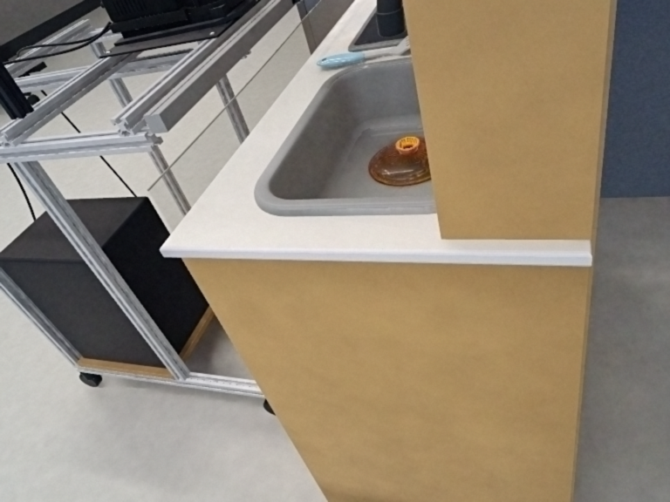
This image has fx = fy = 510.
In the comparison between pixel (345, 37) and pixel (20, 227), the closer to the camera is pixel (345, 37).
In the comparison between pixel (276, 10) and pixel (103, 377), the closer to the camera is pixel (276, 10).
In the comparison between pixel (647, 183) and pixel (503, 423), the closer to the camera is pixel (503, 423).
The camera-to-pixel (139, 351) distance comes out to 0.882m.
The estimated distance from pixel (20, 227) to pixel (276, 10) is 1.388m.
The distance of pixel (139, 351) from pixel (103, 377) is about 0.236m.
